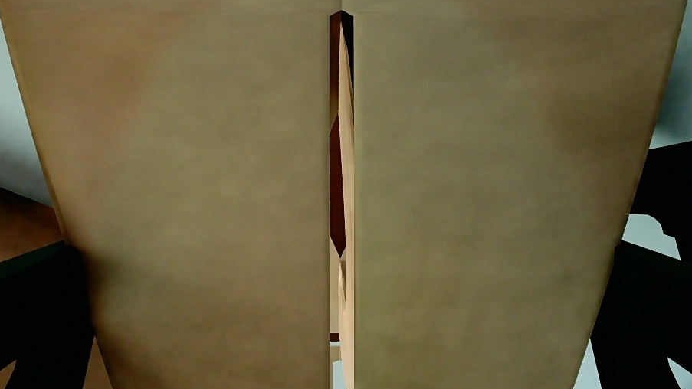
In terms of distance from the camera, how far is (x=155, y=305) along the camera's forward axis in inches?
4.25

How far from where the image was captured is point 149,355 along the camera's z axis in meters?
0.109

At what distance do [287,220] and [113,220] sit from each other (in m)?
0.023

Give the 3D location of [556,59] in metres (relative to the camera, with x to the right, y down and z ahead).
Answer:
(0.028, -0.018, 0.108)

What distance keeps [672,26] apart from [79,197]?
8.2cm

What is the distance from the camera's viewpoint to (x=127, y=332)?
109 mm

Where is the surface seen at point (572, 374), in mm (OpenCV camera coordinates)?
(30, 24, 110)

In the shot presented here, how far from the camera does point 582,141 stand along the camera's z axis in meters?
0.107

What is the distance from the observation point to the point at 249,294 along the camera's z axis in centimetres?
10.8

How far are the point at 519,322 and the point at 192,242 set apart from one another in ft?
0.147

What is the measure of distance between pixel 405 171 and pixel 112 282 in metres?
0.042

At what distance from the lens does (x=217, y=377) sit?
10.9 centimetres

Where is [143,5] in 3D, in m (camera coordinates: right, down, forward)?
(-0.027, -0.025, 0.108)

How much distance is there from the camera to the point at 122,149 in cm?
10.7

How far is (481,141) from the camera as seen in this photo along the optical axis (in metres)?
0.107

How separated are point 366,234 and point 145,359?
0.112ft

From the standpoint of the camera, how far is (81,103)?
0.107 m
